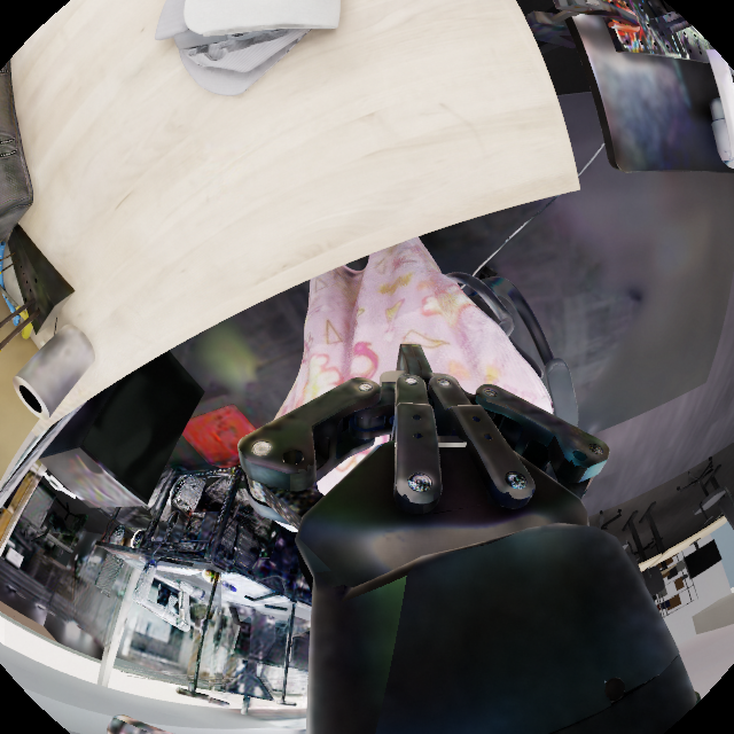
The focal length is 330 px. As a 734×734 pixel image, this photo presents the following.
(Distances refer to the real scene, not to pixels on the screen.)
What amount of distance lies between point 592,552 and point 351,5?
0.429 meters

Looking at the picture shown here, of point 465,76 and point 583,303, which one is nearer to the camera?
point 465,76

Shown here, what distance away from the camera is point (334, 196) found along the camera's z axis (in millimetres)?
324

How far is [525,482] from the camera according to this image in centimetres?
7.5

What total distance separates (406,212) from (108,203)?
0.405 metres

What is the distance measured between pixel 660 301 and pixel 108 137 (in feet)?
7.112

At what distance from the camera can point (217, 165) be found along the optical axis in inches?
11.66

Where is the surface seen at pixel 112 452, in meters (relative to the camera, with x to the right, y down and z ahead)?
(-1.068, 0.359, 1.042)

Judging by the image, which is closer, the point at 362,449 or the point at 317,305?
the point at 362,449

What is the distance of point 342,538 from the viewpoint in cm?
6.6

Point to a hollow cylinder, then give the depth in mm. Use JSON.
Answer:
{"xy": [38, 393], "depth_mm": 324}

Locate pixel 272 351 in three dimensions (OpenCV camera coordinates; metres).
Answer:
(-0.459, -0.075, 1.531)

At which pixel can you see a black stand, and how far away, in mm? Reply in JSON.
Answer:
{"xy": [26, 270], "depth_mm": 323}

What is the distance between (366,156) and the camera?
296 mm

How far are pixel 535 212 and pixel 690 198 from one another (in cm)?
98.4

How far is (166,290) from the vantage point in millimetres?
395

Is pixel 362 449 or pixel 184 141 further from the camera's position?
pixel 184 141

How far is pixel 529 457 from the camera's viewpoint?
0.115 meters

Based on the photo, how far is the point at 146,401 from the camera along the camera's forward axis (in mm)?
1299
